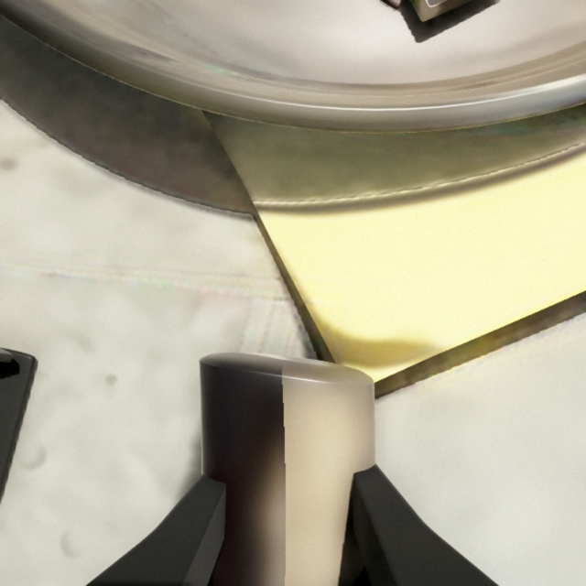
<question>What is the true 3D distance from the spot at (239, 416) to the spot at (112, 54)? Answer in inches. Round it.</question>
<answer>Just about 3 in.</answer>
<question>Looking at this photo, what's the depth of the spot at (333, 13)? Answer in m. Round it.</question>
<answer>Roughly 0.12 m.</answer>
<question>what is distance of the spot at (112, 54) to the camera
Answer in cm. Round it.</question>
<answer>About 10 cm from the camera.</answer>
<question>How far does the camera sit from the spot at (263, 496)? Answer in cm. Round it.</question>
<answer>About 9 cm.</answer>
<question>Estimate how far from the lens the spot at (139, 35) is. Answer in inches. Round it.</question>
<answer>Its depth is about 5 in.</answer>
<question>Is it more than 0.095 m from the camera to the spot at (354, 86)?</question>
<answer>yes</answer>
